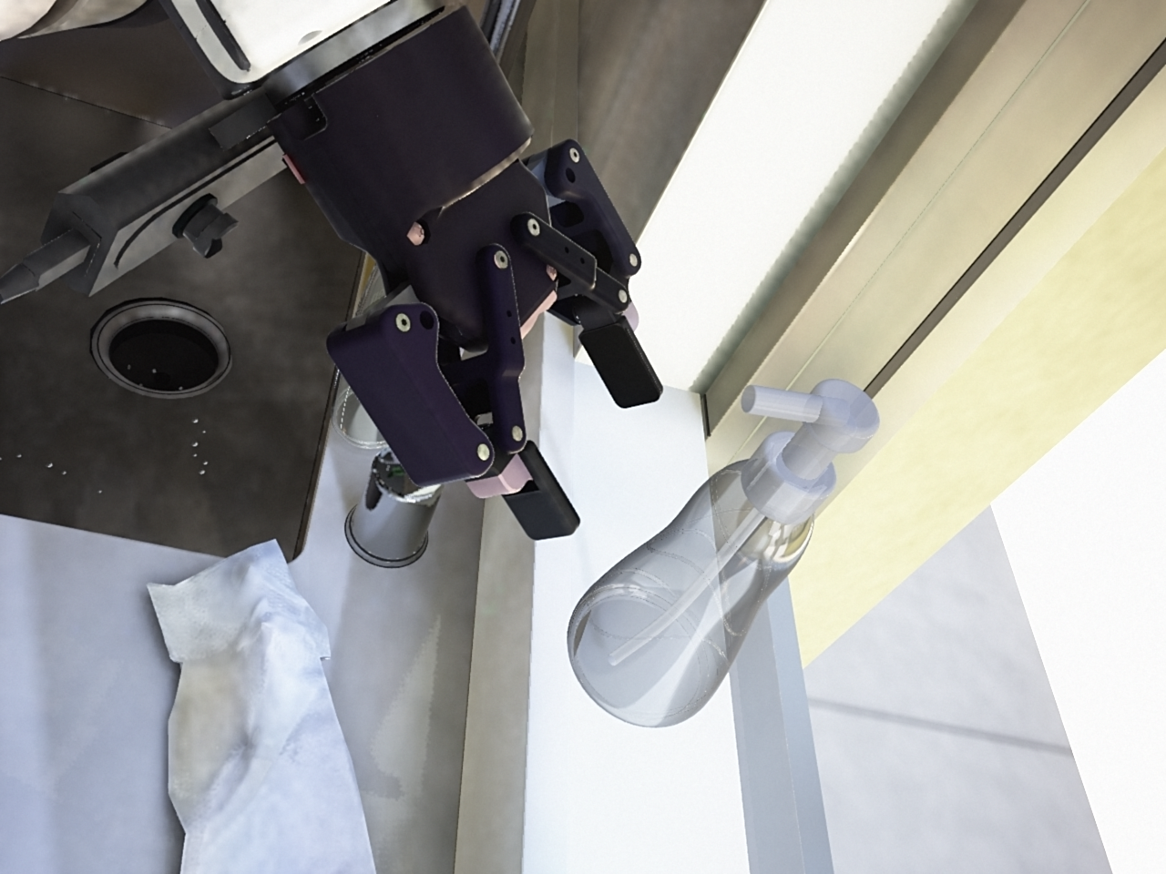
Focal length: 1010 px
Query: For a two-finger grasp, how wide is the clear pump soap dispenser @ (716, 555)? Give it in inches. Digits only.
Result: 2.4
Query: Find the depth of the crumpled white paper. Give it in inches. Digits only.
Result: 18.0
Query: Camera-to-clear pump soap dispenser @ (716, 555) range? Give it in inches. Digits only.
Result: 15.0
